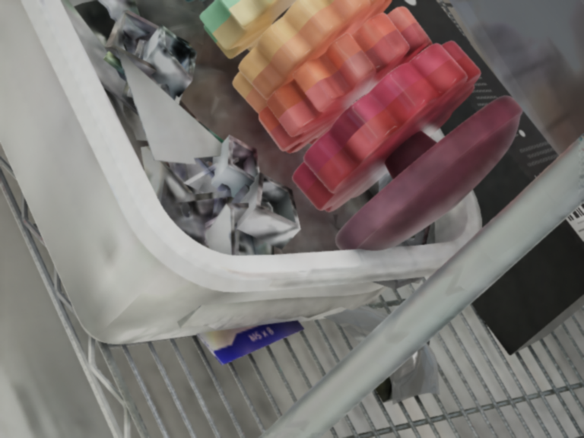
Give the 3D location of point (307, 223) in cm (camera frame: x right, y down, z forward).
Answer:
(1.1, 0.4, 108.2)

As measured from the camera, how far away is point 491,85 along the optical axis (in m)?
1.27

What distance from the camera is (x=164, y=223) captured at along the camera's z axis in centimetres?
90.0

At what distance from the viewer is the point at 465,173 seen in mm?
965

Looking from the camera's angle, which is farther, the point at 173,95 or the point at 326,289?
the point at 326,289

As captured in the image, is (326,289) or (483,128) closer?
(483,128)

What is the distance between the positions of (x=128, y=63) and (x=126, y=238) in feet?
0.36

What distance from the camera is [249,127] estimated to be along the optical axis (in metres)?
1.10

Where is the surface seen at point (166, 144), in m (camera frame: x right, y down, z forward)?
(-0.078, -0.046, 0.940)

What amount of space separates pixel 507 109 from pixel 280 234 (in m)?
0.17

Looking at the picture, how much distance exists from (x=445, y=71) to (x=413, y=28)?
44mm

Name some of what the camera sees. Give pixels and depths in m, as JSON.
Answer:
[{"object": "bracket", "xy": [232, 175], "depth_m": 0.955}, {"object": "stacking gear", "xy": [413, 103], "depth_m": 0.959}, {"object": "dark maroon disc", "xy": [472, 143], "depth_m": 0.955}]

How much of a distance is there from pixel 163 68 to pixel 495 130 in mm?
217

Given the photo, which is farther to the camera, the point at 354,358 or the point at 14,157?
the point at 14,157

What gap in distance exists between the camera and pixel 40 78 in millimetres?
997

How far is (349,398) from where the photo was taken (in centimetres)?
86.3

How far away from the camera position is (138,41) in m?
1.01

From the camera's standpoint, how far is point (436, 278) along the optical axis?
80.5 cm
